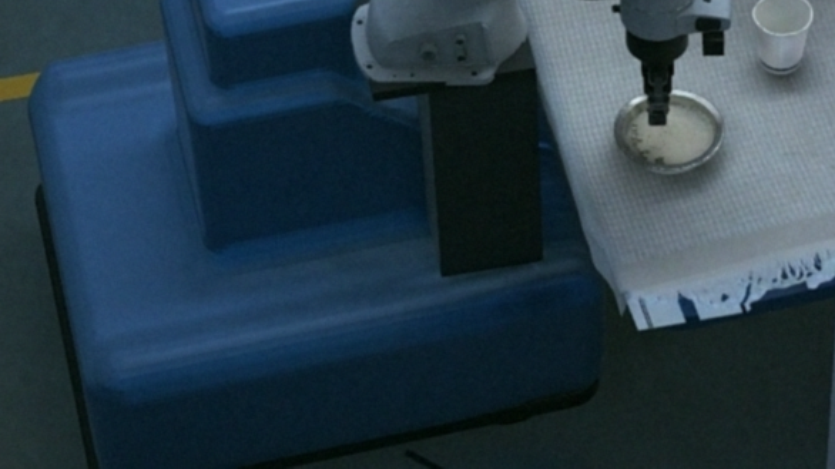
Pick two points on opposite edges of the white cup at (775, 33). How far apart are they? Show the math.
Actual size ≈ 6.2 cm
Edges: (756, 33), (806, 33)
Size in the image = 806 − 756 = 50 px
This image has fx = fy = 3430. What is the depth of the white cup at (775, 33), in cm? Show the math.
Distance from the camera = focal length × actual size / size in the image = 3430 × 6.2 / 50 = 425.3 cm
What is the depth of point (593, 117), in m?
4.303
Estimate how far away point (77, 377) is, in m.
4.848
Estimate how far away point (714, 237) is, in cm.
416.8
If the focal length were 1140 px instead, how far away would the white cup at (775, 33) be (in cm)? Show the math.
Distance from the camera = focal length × actual size / size in the image = 1140 × 6.2 / 50 = 141.4 cm
